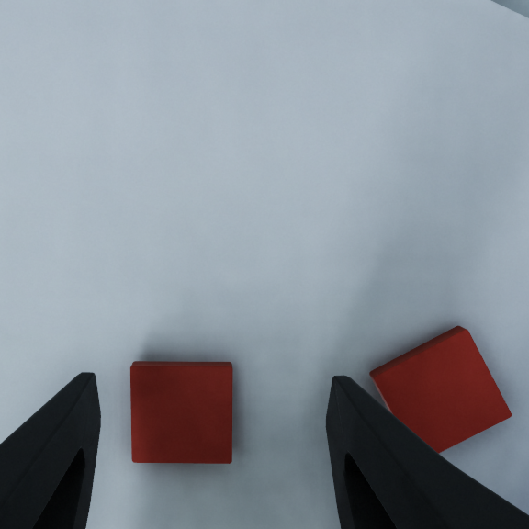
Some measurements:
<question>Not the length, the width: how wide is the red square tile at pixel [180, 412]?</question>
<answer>2.5 cm</answer>
